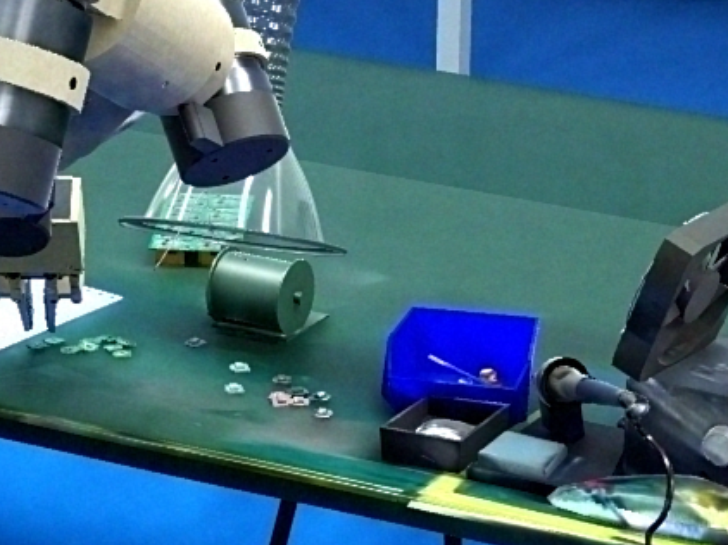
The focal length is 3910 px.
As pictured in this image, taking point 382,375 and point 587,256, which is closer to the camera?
point 382,375

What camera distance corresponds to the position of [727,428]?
9.304 ft

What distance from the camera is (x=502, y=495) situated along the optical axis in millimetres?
2862

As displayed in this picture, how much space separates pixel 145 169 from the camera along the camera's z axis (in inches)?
141.15

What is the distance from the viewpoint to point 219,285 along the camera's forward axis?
316.7 cm

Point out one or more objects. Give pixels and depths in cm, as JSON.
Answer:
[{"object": "solder holder", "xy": [252, 290], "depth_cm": 315.3}]

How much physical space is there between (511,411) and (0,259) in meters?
0.41

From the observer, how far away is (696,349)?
9.568ft

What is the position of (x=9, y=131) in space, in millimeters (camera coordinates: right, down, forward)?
(-208, -82, 2286)

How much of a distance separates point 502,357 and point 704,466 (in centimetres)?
27.4

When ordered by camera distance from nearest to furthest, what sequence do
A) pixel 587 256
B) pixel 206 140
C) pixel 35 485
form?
1. pixel 206 140
2. pixel 587 256
3. pixel 35 485

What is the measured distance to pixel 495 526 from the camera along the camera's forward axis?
2832mm

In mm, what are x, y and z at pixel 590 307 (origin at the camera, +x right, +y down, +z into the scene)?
(188, 29, 3251)

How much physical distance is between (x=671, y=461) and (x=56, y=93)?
2.438 feet

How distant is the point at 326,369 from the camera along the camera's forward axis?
3.10 metres

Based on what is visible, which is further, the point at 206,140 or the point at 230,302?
the point at 230,302

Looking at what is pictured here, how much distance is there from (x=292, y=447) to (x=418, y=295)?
36.1cm

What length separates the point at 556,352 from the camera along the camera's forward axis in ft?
10.33
